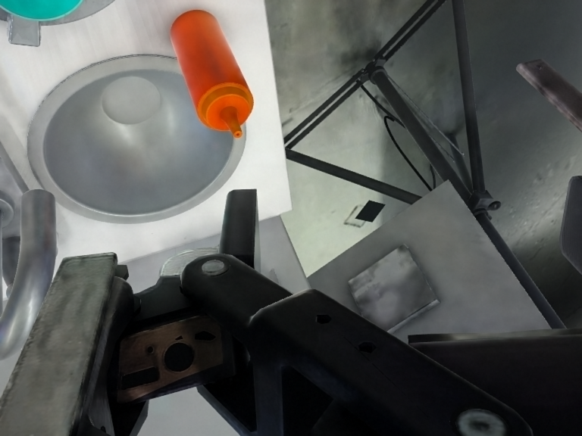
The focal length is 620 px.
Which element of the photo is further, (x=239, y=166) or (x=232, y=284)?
(x=239, y=166)

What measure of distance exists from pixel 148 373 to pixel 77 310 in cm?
2.2

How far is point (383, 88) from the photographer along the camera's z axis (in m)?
1.011

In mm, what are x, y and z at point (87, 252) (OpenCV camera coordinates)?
(-179, 30, 544)

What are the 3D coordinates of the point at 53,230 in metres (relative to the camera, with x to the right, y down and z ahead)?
(-0.136, 0.007, 0.353)

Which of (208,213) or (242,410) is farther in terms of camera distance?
(208,213)

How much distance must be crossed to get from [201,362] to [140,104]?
0.443m

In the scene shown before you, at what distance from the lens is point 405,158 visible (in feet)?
3.088

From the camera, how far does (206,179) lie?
0.532 meters

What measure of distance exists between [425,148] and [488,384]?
852 millimetres

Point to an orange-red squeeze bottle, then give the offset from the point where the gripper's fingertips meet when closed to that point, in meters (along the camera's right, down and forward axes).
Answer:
[210, 53], offset (-0.079, -0.096, 0.208)

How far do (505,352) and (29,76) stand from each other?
1.293 ft

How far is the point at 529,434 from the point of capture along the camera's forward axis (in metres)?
0.069

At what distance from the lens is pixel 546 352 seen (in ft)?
0.304

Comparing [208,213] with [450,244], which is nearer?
[208,213]

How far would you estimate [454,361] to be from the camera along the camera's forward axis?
91mm

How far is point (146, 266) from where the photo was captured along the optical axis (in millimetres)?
564

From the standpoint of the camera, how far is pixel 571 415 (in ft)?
0.261
